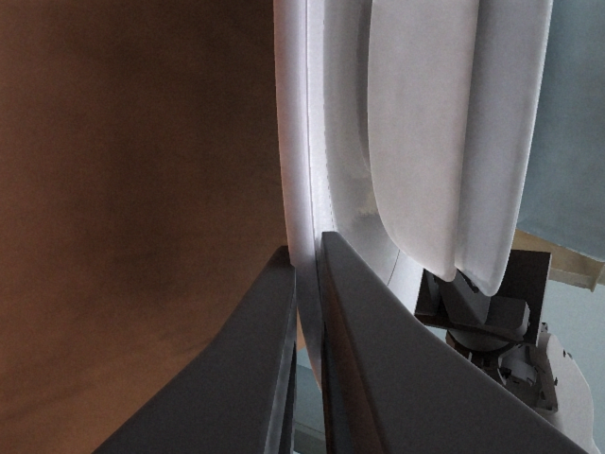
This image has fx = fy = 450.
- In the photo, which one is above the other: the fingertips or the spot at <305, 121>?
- The spot at <305, 121>.
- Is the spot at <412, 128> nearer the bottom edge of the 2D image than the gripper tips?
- No.
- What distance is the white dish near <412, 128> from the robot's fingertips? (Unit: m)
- Approximately 0.046 meters.
